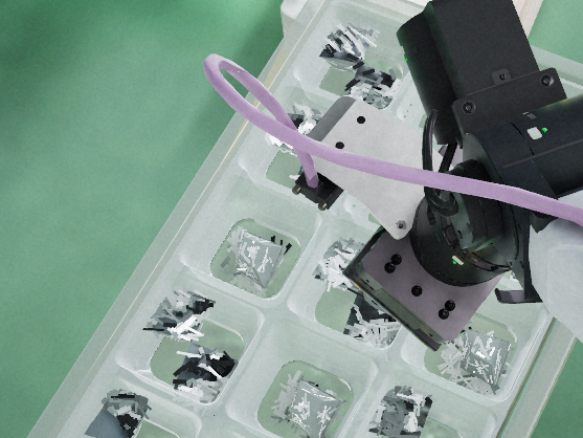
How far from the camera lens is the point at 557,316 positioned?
1.613 feet

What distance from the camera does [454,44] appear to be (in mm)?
555

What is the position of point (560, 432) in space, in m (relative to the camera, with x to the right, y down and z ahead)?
(0.352, 0.279, 1.605)

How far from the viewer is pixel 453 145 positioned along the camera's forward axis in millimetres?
617

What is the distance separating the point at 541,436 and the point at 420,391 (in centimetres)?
61.4

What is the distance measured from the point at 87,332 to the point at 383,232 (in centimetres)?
111.1

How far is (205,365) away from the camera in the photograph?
1.06 meters

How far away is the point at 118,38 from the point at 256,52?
8.73 inches

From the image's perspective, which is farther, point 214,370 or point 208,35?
point 208,35

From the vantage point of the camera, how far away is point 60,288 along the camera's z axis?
174.5 cm

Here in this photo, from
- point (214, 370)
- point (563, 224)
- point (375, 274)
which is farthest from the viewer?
point (214, 370)

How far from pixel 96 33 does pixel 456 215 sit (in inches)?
58.86

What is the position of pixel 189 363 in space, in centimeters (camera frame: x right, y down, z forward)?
(-8.8, 12.5, 106.3)

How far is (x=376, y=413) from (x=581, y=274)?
0.61 meters

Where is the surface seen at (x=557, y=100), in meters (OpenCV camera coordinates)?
(0.120, -0.054, 0.553)

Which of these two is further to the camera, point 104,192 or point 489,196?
point 104,192

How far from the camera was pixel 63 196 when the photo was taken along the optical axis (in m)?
1.81

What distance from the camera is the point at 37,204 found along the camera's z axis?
180.7cm

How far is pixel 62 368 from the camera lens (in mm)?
1692

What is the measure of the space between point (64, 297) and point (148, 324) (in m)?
0.68

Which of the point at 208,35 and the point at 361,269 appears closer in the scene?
the point at 361,269

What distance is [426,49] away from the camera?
58.0 cm

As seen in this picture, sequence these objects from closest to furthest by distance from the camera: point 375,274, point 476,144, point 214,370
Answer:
point 476,144
point 375,274
point 214,370
